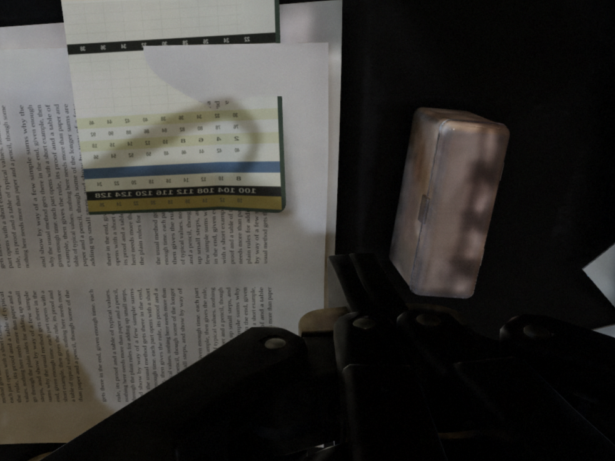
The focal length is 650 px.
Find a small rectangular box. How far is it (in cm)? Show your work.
Location: (427, 253)
Endpoints: (431, 296), (464, 110)
Apparent span = √((464 - 431)² + (296 - 110)²) = 189 px
Real span ≈ 8.4 cm
Depth = focal length · real span / apparent span = 650 · 8.4 / 189 = 28.9 cm
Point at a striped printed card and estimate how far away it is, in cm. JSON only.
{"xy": [128, 139], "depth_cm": 30.9}
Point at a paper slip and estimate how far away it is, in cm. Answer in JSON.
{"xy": [610, 259], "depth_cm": 33.6}
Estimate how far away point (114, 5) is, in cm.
29.0
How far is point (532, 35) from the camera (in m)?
0.30
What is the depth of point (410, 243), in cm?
30.0
